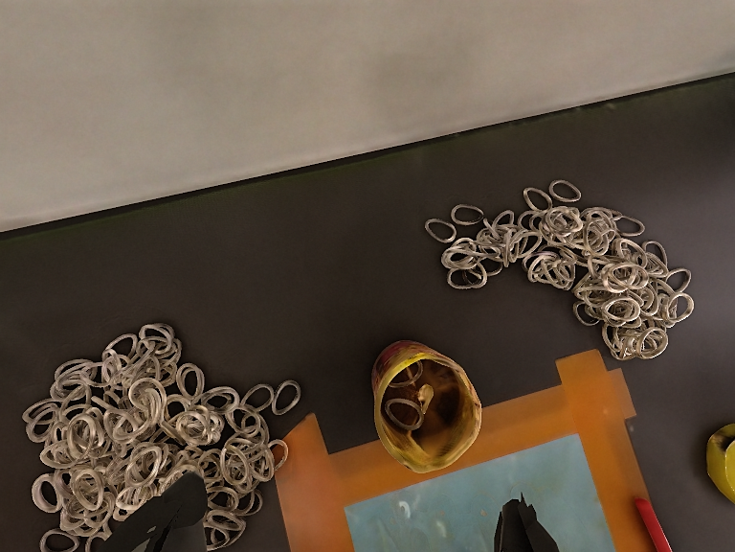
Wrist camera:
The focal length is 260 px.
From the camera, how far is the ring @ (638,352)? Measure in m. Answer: 0.212m
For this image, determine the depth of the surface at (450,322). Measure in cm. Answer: 23.7cm
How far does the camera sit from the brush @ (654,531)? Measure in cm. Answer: 21.3cm
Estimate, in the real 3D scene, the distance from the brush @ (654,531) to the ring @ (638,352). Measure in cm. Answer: 14.6cm
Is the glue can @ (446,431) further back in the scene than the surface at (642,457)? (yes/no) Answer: no
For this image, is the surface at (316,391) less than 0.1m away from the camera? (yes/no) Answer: no
